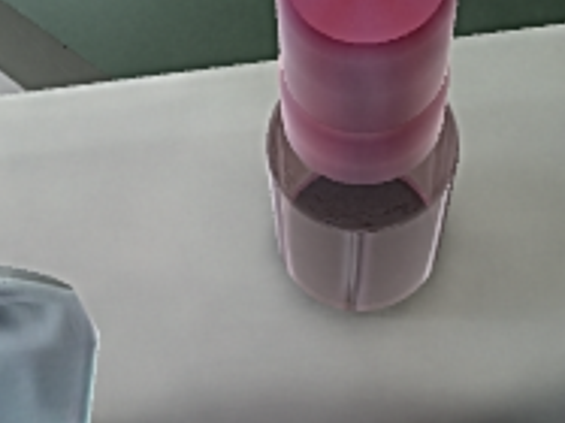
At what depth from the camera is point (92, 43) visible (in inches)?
34.16

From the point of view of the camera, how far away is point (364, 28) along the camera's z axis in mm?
211

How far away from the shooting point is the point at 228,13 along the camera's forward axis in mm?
871

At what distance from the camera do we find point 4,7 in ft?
2.94

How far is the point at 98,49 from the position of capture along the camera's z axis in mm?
866

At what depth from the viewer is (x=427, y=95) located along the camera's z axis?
0.768 feet

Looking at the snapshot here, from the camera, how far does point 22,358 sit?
15.9 centimetres

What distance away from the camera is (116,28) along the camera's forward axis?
0.87 metres

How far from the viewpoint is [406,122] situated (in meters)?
0.24
